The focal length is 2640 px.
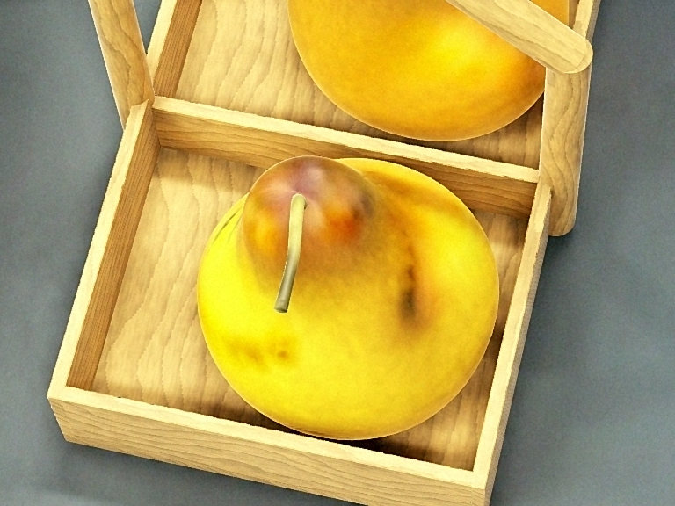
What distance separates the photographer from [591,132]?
0.747 metres

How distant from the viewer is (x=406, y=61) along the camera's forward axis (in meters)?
0.698

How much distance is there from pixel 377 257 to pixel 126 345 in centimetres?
10.1

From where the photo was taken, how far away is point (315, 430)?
2.244 feet

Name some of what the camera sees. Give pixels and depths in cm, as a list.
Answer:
- yellow pear (338, 307): 65.5 cm

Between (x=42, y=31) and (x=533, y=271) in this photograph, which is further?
(x=42, y=31)

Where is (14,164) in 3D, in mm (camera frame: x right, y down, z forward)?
(-92, -25, 751)

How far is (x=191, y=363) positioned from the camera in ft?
2.363

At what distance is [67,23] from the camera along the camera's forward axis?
0.768 metres

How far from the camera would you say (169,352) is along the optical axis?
72.2 cm

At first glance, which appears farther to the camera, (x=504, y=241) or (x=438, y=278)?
(x=504, y=241)

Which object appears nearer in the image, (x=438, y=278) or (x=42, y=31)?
(x=438, y=278)

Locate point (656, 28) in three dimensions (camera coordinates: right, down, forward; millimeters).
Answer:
(91, -64, 759)

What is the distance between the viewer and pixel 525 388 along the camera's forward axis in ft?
2.357

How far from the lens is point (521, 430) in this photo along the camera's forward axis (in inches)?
28.10

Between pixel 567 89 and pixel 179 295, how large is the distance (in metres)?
0.139

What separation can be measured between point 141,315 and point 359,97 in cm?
8.6

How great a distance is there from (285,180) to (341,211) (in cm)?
1.6
